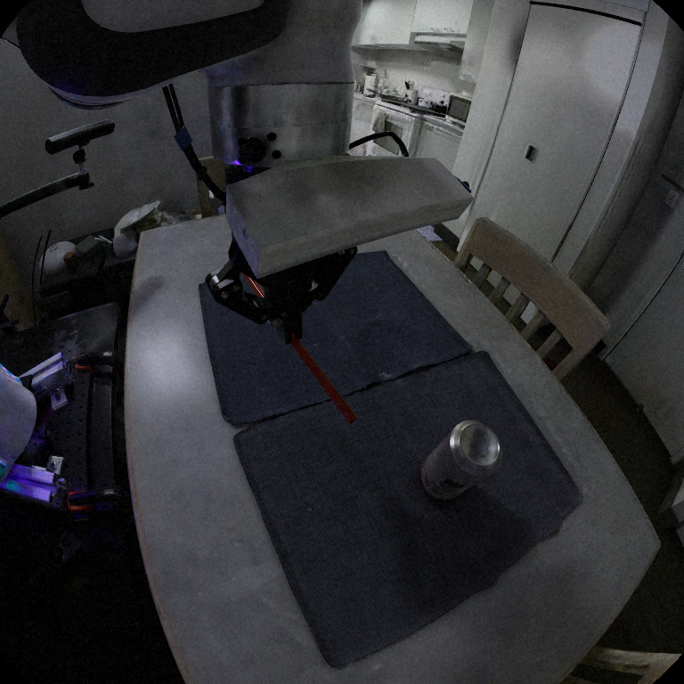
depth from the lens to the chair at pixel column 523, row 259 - 64 centimetres
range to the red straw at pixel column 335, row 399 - 26 centimetres
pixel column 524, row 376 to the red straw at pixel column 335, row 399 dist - 44 centimetres
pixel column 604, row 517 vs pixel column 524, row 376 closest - pixel column 604, row 517
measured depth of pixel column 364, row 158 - 15 centimetres
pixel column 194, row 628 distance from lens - 22 centimetres
